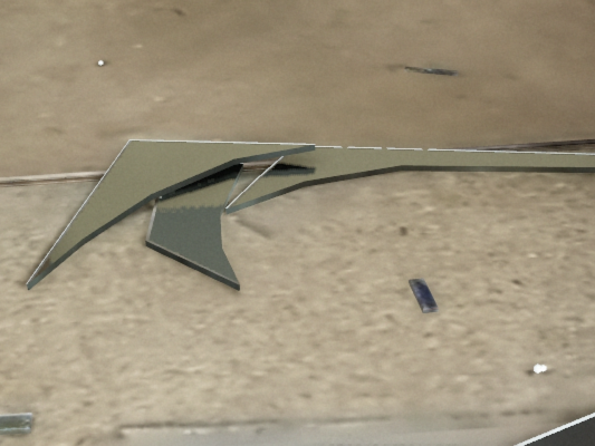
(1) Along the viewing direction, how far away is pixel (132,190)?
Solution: 514 mm
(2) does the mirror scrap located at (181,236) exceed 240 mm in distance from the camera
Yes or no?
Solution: yes
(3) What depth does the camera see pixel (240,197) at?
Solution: 512 mm
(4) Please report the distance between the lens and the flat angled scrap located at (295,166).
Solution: 531 mm
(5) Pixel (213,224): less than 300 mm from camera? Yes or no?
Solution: no
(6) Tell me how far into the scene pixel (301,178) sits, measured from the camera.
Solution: 523 mm
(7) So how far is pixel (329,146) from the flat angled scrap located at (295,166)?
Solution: 20 mm
